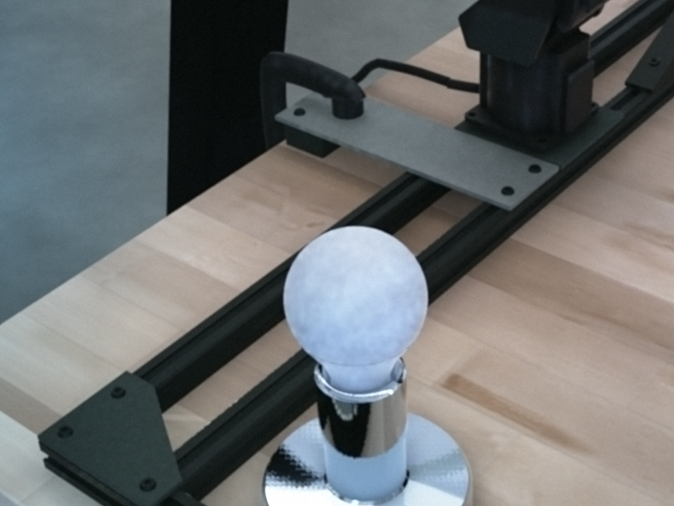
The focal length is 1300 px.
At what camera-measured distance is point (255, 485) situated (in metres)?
0.633

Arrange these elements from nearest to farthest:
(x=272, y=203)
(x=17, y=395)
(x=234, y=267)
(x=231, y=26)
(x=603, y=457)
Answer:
(x=603, y=457) → (x=17, y=395) → (x=234, y=267) → (x=272, y=203) → (x=231, y=26)

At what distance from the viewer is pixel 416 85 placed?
3.098ft

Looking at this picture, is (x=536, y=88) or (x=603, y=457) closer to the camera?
(x=603, y=457)

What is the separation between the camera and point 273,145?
0.930m

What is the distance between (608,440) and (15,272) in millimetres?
1559

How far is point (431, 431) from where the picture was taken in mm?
625

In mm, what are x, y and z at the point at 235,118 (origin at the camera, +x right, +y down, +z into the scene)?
(-91, -120, 1163)

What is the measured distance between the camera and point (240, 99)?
1.155 metres

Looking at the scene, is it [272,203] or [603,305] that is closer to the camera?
[603,305]

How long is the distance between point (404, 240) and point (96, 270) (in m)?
0.187

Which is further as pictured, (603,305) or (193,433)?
(603,305)

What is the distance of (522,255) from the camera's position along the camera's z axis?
0.771m

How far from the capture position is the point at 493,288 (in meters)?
0.747

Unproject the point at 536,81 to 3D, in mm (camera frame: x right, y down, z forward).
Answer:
(123, -106, 800)

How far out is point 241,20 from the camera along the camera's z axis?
3.612 ft

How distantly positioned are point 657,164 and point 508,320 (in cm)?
19.0

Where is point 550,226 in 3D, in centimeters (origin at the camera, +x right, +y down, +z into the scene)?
(13.0, -1.6, 79.3)

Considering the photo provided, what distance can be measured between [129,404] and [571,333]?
0.242 m

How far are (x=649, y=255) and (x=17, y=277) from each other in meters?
1.459

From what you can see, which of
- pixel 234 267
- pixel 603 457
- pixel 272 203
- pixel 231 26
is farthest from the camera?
pixel 231 26

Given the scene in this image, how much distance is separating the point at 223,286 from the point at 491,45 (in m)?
0.217

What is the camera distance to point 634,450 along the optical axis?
2.091ft
